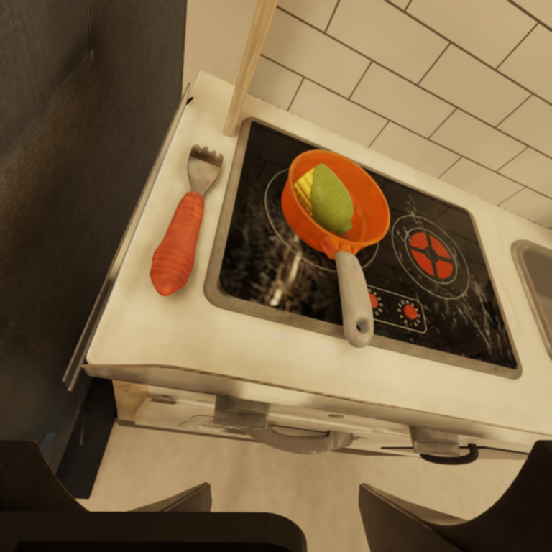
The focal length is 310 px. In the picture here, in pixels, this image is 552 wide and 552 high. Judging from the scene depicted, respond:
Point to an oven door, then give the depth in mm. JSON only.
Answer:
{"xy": [200, 419], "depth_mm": 340}

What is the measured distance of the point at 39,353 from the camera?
422 millimetres

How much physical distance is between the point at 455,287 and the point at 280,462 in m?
0.711

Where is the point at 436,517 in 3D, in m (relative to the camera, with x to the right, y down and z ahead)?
(0.042, 0.063, 0.081)

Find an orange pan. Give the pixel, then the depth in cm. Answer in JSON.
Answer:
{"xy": [371, 213], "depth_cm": 26.5}

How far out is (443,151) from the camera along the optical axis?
0.338m

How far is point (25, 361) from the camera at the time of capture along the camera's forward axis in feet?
1.281

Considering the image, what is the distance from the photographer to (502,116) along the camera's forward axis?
0.301 meters

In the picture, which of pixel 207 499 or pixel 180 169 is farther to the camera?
pixel 180 169

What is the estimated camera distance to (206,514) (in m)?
0.034

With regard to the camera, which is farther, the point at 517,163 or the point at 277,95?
the point at 517,163

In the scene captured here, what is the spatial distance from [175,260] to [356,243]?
0.122 meters

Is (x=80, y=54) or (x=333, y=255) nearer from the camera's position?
(x=333, y=255)

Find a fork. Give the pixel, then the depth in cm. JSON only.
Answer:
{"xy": [176, 238], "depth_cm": 18.5}

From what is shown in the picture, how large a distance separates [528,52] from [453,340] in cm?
24.5

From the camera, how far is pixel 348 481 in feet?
2.738

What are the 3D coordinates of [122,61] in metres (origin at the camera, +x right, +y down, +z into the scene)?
(-0.228, -0.319, 0.460)

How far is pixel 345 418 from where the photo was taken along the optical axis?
28.2cm

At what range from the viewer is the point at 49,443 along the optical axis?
543mm

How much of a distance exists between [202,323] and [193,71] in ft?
5.206
